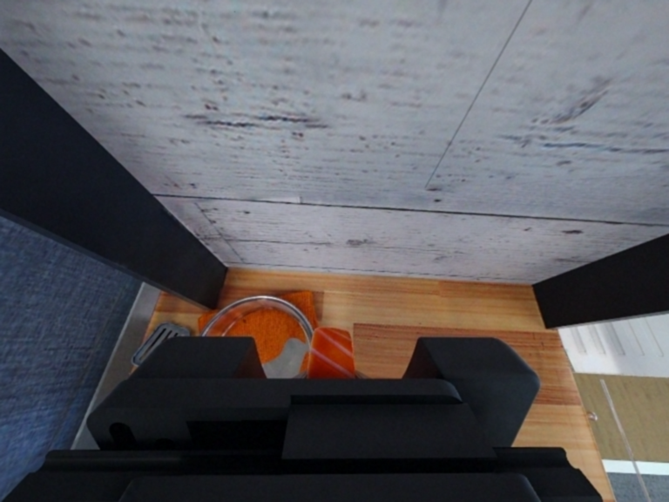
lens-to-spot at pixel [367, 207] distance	143 millimeters
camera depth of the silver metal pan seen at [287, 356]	208 millimeters
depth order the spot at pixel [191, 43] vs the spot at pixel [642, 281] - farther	The spot at pixel [642, 281]
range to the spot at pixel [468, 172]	113 millimeters
